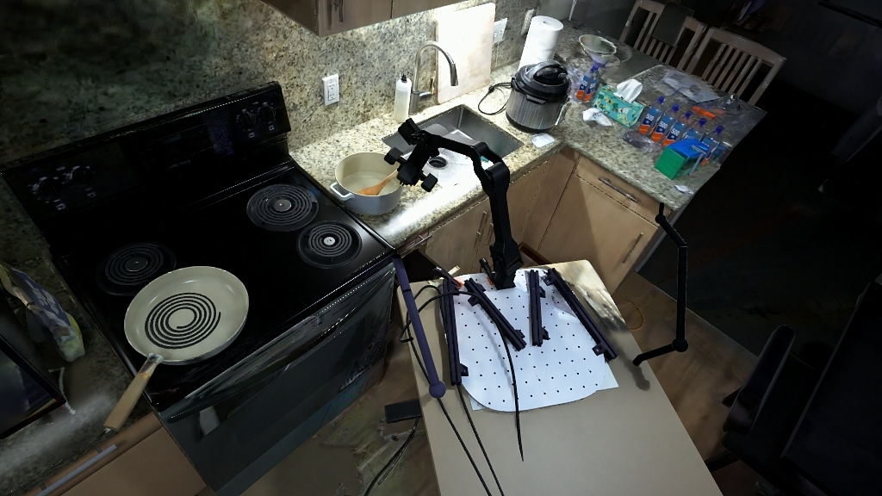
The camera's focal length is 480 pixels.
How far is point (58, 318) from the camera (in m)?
1.089
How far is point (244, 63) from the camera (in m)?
1.483
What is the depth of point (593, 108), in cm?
241.8
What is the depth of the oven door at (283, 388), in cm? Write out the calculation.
Physical span ~ 74.9 cm
Edge pixels: (184, 452), (389, 322)
Span in pixels = sqrt((389 - 184)**2 + (452 - 322)**2) = 243 px
Depth = focal length * physical span / span in pixels = 480 * 74.9 / 243 = 148.0 cm
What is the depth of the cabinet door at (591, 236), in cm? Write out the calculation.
Physical span ~ 46.0 cm
Edge pixels: (555, 213), (634, 263)
Span in pixels = sqrt((634 - 555)**2 + (263 - 213)**2) = 93 px
Depth = focal length * physical span / span in pixels = 480 * 46.0 / 93 = 237.4 cm
